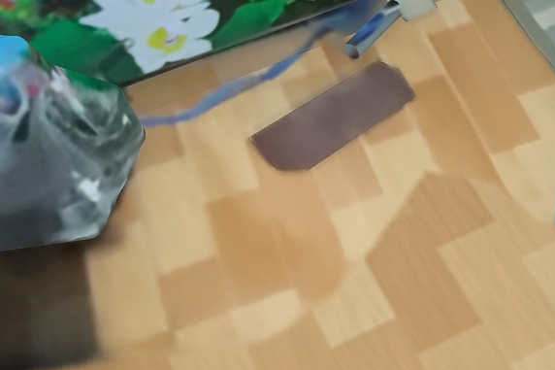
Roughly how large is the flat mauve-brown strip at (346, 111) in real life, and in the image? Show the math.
Actual size ≈ 22.7 cm
Endpoints: (267, 160), (404, 77)
Size in the image = sqrt((404 - 267)^2 + (160 - 77)^2) = 160 px
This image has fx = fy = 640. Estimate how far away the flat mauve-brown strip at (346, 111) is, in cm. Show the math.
Depth = focal length * actual size / size in the image = 640 * 22.7 / 160 = 90.8 cm
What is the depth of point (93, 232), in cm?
76.6
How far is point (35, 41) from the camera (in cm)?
74.5
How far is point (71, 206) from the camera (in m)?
0.747
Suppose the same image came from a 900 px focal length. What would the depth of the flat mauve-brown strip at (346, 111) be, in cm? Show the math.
Depth = focal length * actual size / size in the image = 900 * 22.7 / 160 = 127.7 cm
